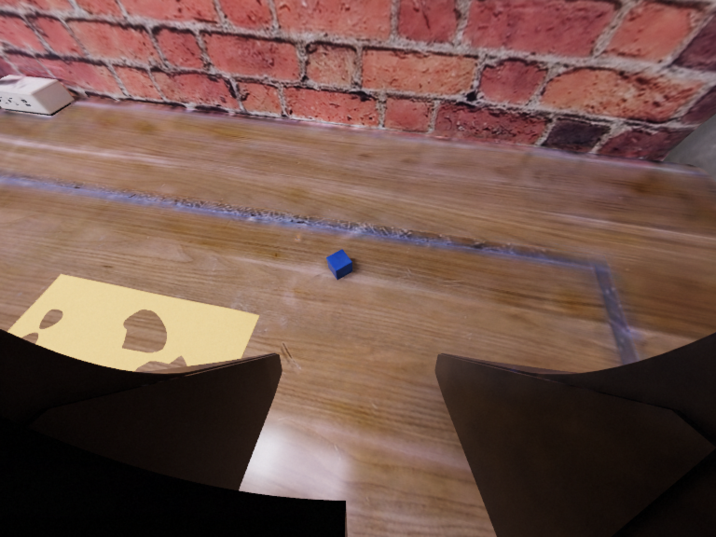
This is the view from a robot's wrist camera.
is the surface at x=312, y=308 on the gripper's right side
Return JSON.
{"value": false}

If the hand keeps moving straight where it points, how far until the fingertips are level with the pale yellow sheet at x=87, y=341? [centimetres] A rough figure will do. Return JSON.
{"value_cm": 15}

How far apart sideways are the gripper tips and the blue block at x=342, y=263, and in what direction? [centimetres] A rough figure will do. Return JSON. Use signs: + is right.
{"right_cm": -2}

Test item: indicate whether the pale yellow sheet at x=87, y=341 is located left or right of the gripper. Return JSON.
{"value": "left"}

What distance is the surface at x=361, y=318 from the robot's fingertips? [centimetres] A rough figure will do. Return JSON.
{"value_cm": 20}

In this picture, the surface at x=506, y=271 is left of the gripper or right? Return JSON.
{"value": "right"}

